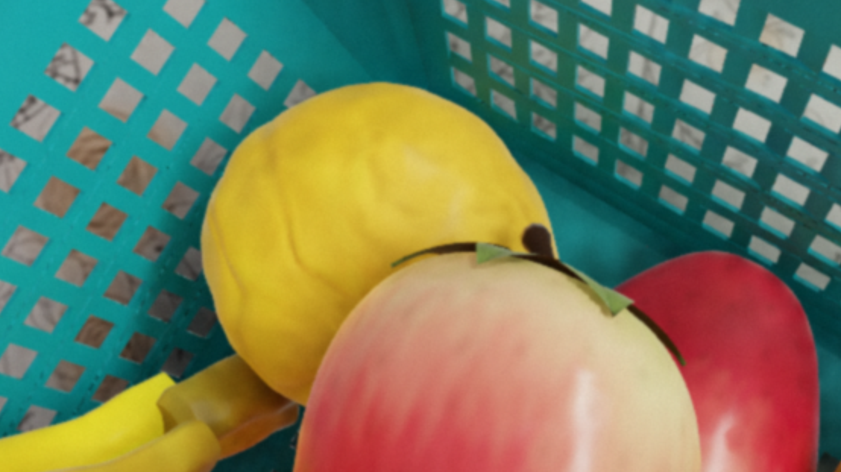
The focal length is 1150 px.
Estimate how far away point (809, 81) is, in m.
0.176
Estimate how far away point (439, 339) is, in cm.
15.0
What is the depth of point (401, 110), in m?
0.194
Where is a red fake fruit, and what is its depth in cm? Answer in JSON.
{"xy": [576, 456], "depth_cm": 14.1}
